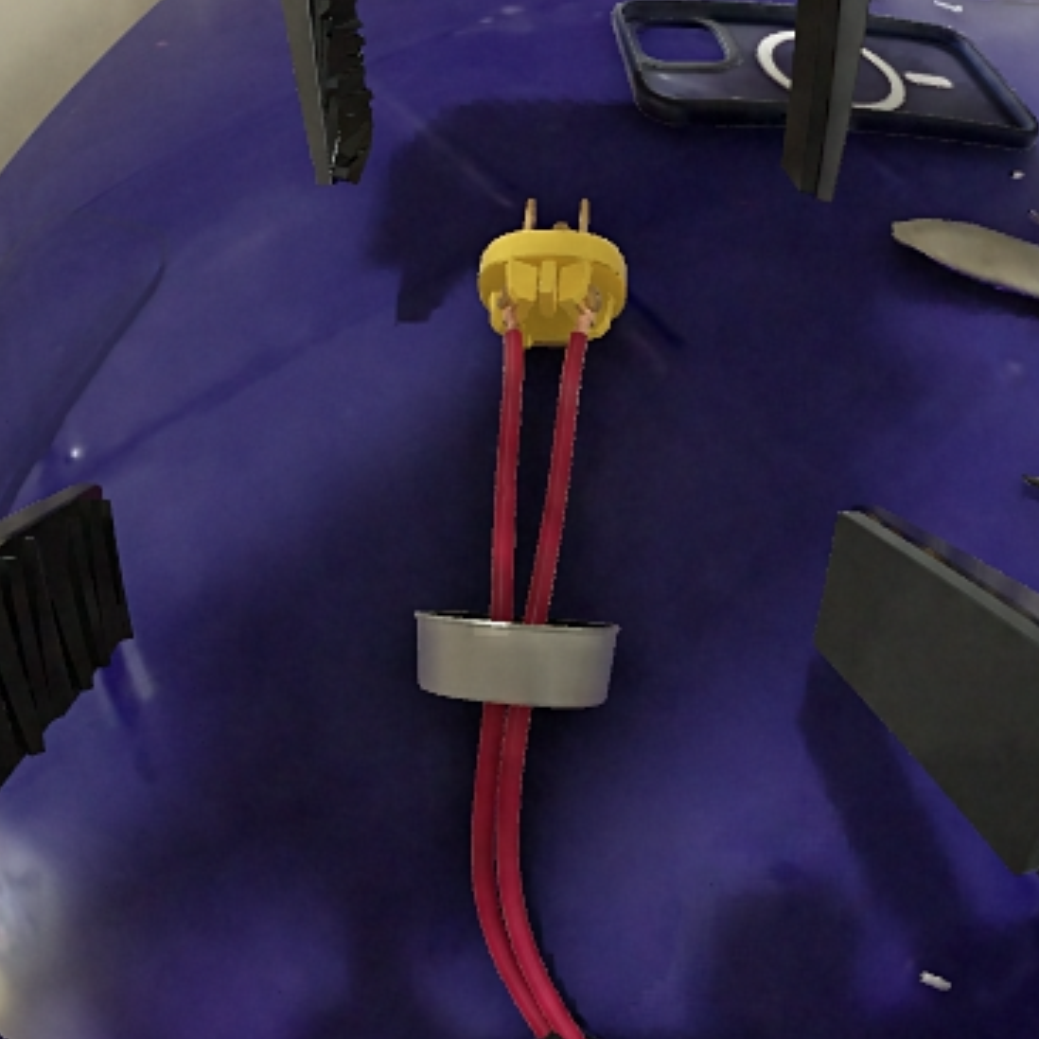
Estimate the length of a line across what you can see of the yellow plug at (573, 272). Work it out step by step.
Real span ≈ 3.2 cm
Opposite edges: (480, 272), (627, 272)
Span in the image = 627 - 480 = 147 px
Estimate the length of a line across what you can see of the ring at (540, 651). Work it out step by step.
Real span ≈ 3.2 cm
Opposite edges: (417, 652), (610, 667)
Span in the image = √((610 - 417)² + (667 - 652)²) = 194 px
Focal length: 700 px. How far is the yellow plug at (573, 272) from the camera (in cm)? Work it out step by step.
Depth = focal length · real span / span in the image = 700 · 3.2 / 147 = 15.2 cm
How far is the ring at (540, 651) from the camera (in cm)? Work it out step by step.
Depth = focal length · real span / span in the image = 700 · 3.2 / 194 = 11.5 cm
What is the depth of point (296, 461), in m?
0.153
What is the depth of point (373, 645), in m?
0.133
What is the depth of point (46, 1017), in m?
0.097
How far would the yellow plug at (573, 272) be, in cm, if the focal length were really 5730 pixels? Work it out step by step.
Depth = focal length · real span / span in the image = 5730 · 3.2 / 147 = 124.7 cm
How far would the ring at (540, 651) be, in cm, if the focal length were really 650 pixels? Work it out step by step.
Depth = focal length · real span / span in the image = 650 · 3.2 / 194 = 10.7 cm
